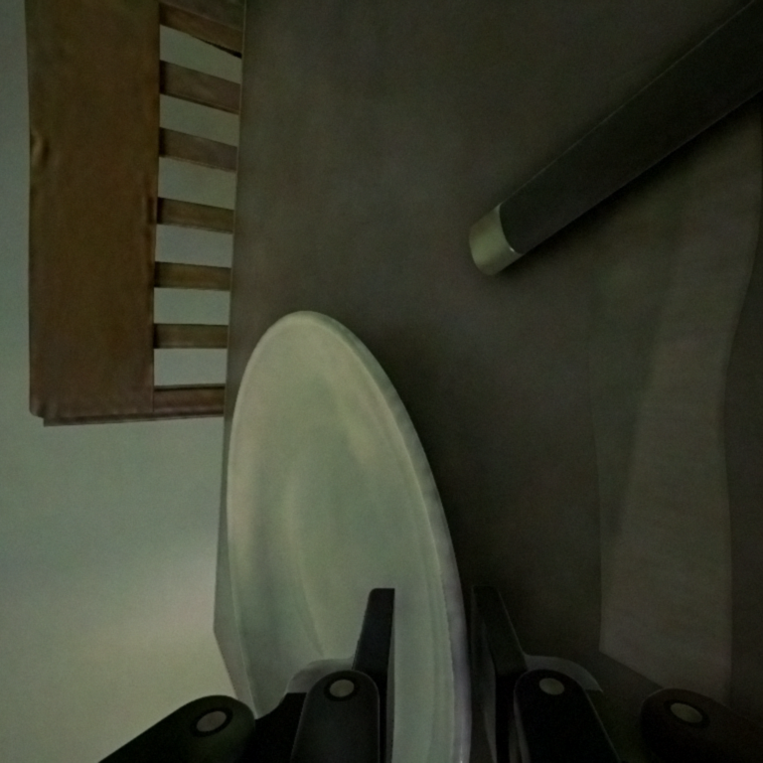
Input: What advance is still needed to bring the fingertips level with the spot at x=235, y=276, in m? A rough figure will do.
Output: 0.22 m
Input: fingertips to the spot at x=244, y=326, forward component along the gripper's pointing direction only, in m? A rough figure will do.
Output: 0.20 m
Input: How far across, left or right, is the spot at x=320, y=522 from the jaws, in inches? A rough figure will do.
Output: Left 2 in
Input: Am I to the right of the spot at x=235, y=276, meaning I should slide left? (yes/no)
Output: Yes
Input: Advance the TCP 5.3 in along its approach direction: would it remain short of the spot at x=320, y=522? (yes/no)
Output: No
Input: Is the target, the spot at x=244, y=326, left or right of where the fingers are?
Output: Left
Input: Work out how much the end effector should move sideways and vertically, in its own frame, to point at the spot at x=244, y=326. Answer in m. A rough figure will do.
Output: Left 0.13 m and up 0.11 m
